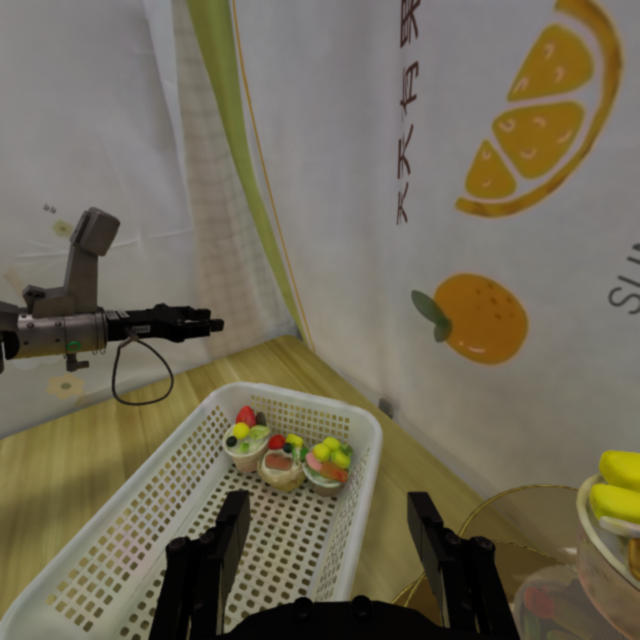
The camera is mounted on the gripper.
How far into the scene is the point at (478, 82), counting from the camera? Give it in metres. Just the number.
0.230
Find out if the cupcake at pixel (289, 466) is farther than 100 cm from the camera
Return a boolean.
false
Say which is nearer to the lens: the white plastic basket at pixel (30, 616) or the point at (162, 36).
white plastic basket at pixel (30, 616)
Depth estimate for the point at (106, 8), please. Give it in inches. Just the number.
15.6
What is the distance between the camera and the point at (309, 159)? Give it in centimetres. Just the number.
44.4
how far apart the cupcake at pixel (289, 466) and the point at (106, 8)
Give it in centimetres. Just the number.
63.7
